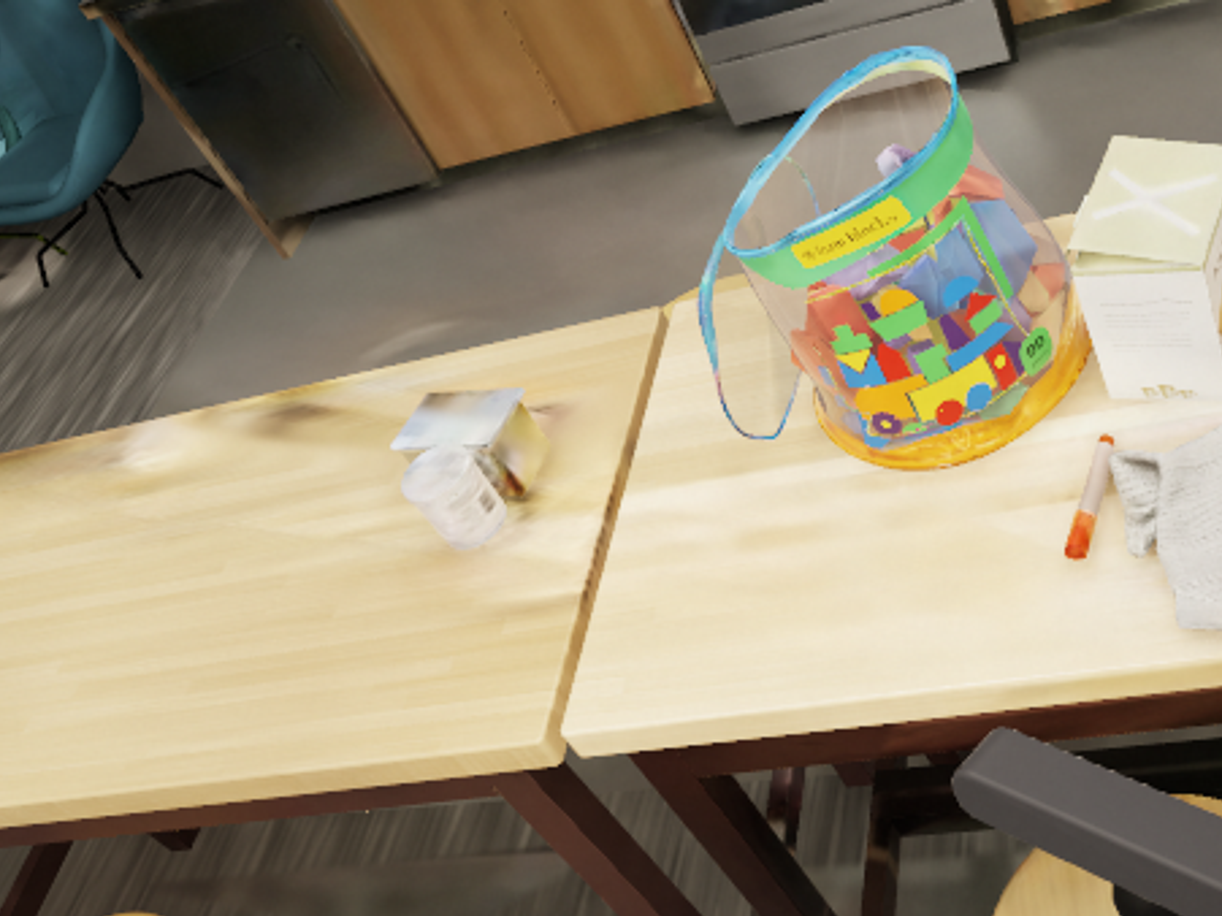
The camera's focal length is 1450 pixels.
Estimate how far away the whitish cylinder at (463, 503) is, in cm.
150.5
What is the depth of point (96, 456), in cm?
193.1
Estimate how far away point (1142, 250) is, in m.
1.19
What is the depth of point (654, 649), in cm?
132.2
